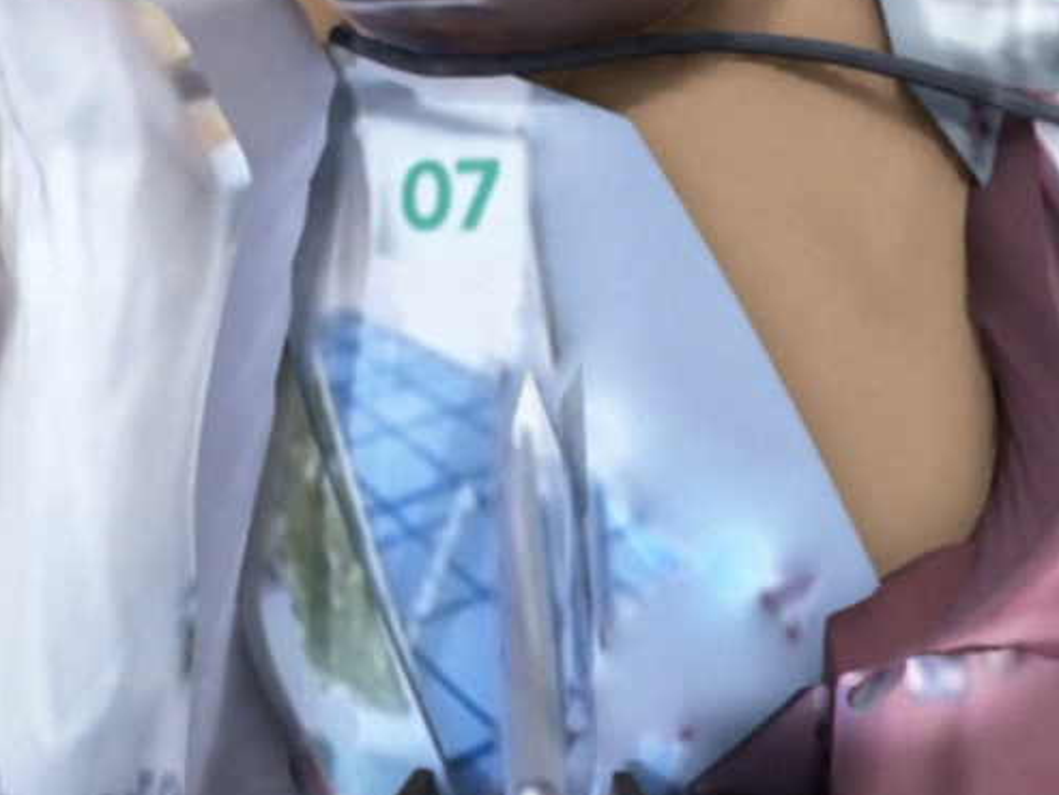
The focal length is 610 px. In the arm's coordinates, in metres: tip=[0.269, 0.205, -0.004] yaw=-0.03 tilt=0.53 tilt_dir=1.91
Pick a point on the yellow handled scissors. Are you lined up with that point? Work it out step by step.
Yellow handled scissors: pixel (559, 581)
Going straight down, the gripper lands at: (527, 783)
Gap right in the picture ≈ 0.006 m
Gap up in the picture ≈ 0.041 m
Picture right, in the arm's axes = (cos(yaw), sin(yaw)) = (cos(-0.03), sin(-0.03)) = (1.000, -0.030)
Picture up, in the arm's axes = (-sin(yaw), cos(yaw)) = (0.030, 1.000)
Move = gap right × picture right + gap up × picture up = 0.006 × (1.000, -0.030) + 0.041 × (0.030, 1.000) = (0.007, 0.041) m
Target = tip + move = (0.269, 0.205) + (0.007, 0.041) = (0.276, 0.246) m
Length of the move = √(0.007² + 0.041²) = 0.042 m
Lined up (within 0.02 m)? 0.042 ≥ 0.02, so no
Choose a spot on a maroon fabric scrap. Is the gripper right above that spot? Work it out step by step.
Maroon fabric scrap: pixel (1057, 407)
Going straight down, the gripper lands at: (527, 783)
Gap right in the picture ≈ 0.096 m
Gap up in the picture ≈ 0.066 m
Picture right, in the arm's axes = (cos(yaw), sin(yaw)) = (cos(-0.03), sin(-0.03)) = (1.000, -0.030)
Picture up, in the arm's axes = (-sin(yaw), cos(yaw)) = (0.030, 1.000)
Move = gap right × picture right + gap up × picture up = 0.096 × (1.000, -0.030) + 0.066 × (0.030, 1.000) = (0.098, 0.063) m
Target = tip + move = (0.269, 0.205) + (0.098, 0.063) = (0.367, 0.268) m
Length of the move = √(0.098² + 0.063²) = 0.117 m
Lined up (within 0.02 m)? 0.117 ≥ 0.02, so no
